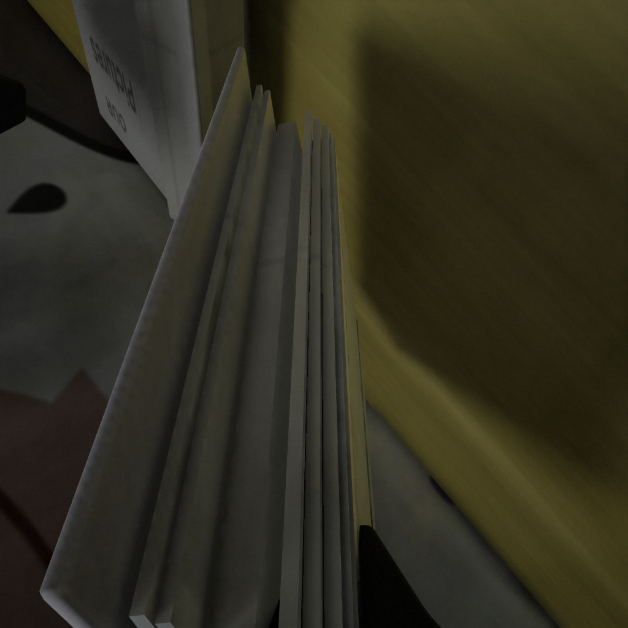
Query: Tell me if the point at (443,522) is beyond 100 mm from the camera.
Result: Yes
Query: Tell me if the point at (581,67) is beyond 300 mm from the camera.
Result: No
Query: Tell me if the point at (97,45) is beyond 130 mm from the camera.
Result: Yes
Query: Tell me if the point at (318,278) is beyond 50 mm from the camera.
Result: Yes
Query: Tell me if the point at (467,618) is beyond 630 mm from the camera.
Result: No
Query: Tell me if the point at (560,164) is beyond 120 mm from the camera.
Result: Yes
